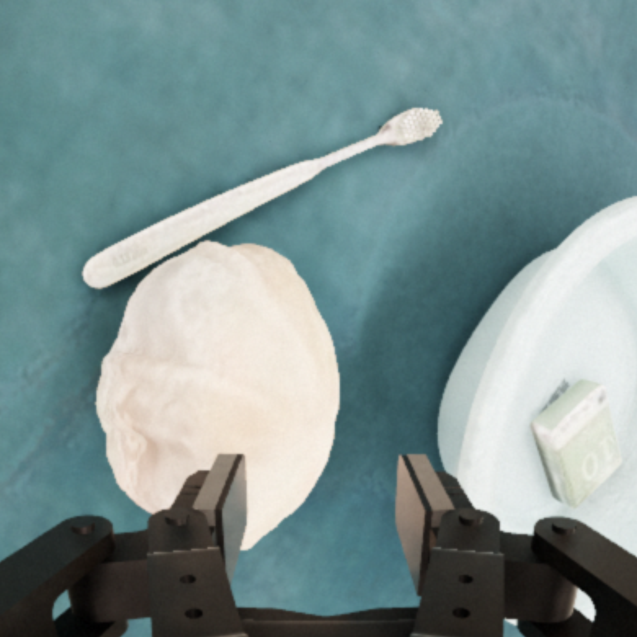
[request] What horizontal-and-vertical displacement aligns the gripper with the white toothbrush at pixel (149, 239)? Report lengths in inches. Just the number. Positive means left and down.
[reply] [2.9, -2.7]
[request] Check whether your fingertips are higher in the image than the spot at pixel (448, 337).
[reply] no
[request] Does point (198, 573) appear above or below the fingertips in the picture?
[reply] below
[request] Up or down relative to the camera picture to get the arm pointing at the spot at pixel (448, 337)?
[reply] up
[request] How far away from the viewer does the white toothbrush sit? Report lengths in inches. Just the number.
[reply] 9.4
